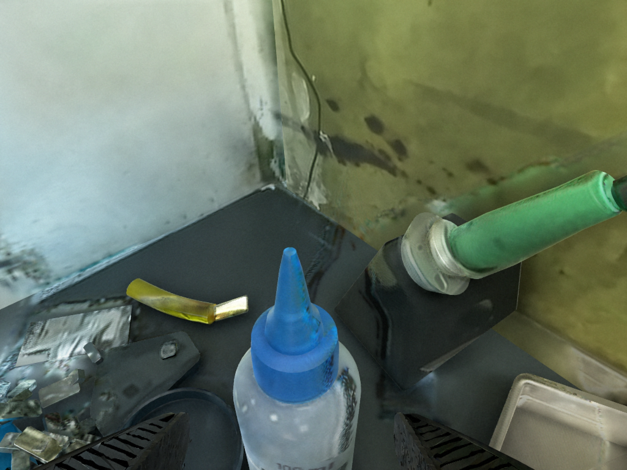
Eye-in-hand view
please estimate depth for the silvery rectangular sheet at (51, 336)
Roughly 19.9 cm
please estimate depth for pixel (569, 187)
Roughly 11.0 cm
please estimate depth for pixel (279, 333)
Roughly 9.8 cm
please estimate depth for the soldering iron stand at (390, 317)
Roughly 16.8 cm
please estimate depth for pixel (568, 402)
Roughly 15.9 cm
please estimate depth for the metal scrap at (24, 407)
Roughly 15.7 cm
